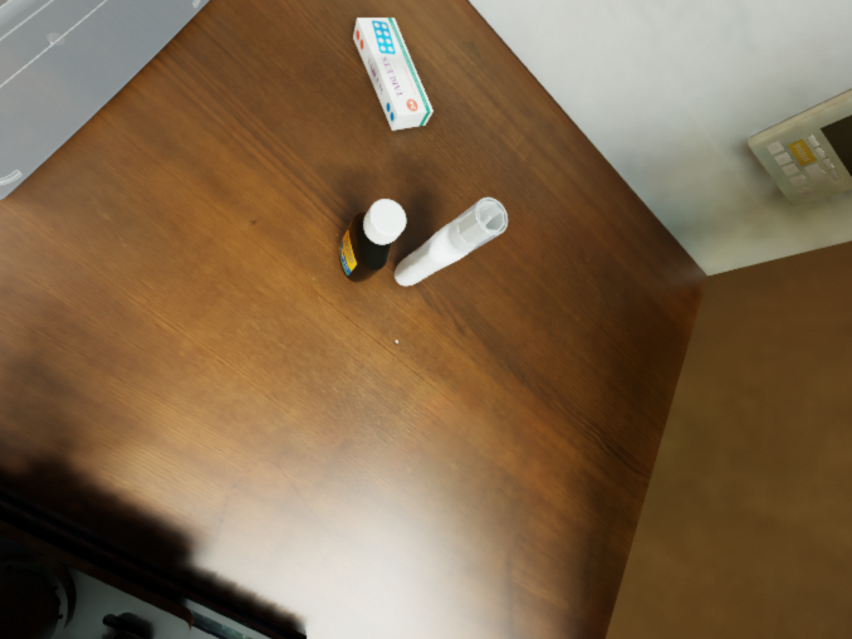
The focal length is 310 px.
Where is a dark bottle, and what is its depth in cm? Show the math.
Location: (353, 261)
Opposite edges: (346, 231), (378, 271)
Apparent size = sqrt((378 - 346)^2 + (271 - 231)^2) = 51 px
Physical size: about 4.9 cm
Distance from the camera = focal length * physical size / apparent size = 310 * 4.9 / 51 = 29.8 cm
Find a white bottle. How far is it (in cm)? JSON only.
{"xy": [424, 266], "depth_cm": 28.3}
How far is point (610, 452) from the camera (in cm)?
43.3
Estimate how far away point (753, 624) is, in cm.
30.4
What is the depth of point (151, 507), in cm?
24.6
